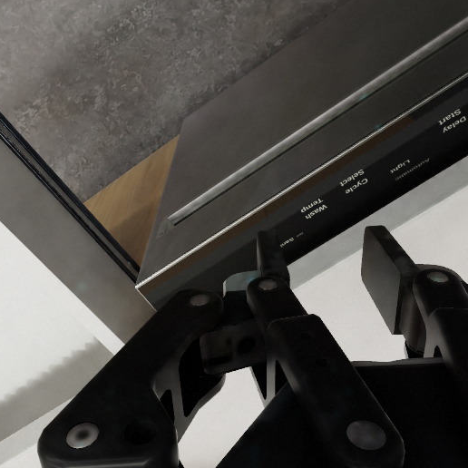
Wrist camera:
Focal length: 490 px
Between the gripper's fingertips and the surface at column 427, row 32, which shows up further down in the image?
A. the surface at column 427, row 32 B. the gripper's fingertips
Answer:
B. the gripper's fingertips
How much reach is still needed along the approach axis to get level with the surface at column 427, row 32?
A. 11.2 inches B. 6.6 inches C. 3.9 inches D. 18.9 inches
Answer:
A. 11.2 inches
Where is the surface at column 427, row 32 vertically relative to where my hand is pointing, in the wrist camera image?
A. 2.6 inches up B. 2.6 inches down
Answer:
A. 2.6 inches up
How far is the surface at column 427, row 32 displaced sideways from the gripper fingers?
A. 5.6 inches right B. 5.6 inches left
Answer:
A. 5.6 inches right
